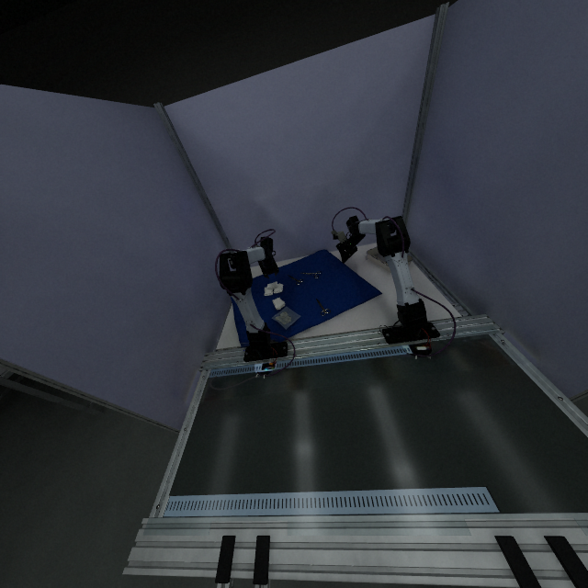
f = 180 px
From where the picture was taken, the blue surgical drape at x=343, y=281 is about 1082 millimeters away.
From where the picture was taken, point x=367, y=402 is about 611 millimeters away.
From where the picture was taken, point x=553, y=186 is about 485 millimeters away.
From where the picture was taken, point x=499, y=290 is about 679 millimeters away.
